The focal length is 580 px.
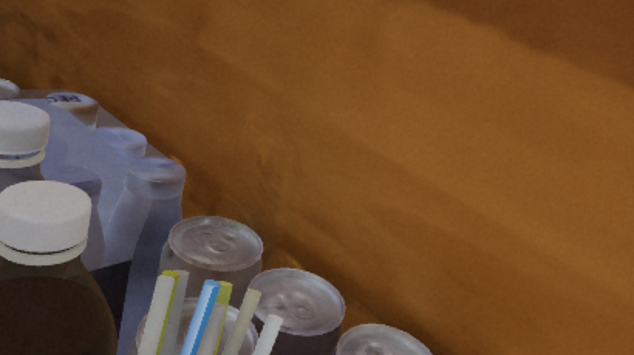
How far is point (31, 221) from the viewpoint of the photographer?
0.618 feet

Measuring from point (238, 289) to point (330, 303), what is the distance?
51 millimetres

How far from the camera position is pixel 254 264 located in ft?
1.094

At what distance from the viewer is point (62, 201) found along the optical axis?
0.201 metres

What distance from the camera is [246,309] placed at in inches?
8.10

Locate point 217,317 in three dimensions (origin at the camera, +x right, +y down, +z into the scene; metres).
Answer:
(-0.034, 0.048, 0.209)

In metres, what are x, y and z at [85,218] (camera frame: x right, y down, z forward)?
(-0.075, 0.013, 0.200)

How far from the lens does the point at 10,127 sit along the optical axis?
0.236m

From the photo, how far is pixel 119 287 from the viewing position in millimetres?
367

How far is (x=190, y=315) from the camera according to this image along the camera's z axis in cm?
28.2

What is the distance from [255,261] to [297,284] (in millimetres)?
27

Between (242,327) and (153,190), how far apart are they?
0.167 meters

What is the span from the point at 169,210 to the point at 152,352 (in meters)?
0.180

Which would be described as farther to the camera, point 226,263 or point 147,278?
point 147,278

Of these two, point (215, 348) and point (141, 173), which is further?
point (141, 173)

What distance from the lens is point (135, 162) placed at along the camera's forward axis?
0.363 metres

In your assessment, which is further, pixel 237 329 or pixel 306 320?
pixel 306 320
